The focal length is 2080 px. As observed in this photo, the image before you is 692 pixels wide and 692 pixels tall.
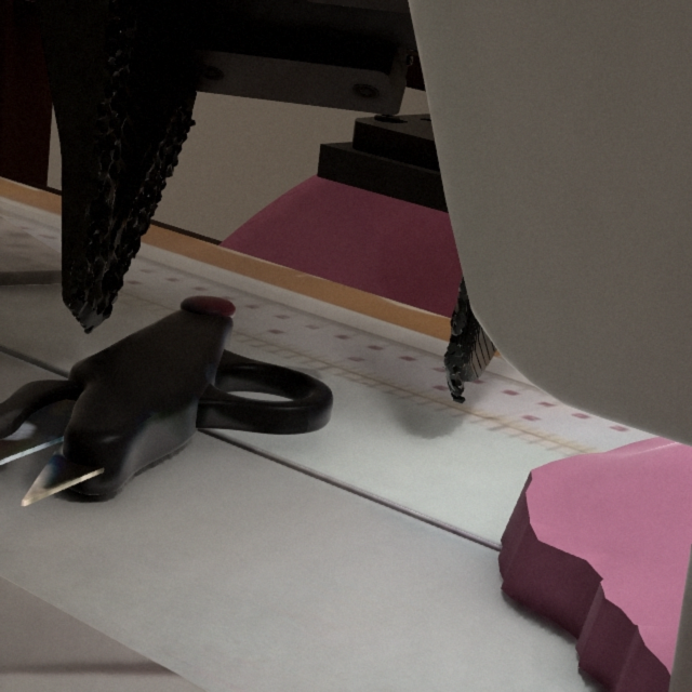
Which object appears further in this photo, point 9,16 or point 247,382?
point 9,16

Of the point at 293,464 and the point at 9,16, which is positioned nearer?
the point at 293,464

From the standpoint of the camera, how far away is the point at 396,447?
0.42 m

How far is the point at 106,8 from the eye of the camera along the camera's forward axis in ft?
1.43

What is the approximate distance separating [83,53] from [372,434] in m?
0.10

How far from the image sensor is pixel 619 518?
339 mm

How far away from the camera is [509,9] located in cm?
20.2

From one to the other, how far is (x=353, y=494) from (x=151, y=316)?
127 millimetres

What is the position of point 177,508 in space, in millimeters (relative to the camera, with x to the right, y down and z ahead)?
(-30, 29, 370)

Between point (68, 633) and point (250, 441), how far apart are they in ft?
0.45

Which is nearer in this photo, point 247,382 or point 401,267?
point 247,382

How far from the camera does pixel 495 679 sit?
312 millimetres

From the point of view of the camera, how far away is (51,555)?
34.2cm

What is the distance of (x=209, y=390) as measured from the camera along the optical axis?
1.345 feet

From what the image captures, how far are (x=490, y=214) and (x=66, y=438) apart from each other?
0.552ft

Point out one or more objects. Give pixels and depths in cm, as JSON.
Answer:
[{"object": "black thread scissors", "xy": [124, 388], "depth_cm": 39.5}]

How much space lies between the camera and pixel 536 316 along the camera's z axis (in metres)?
0.22

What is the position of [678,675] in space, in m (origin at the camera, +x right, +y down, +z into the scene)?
(0.035, 0.034, 0.218)
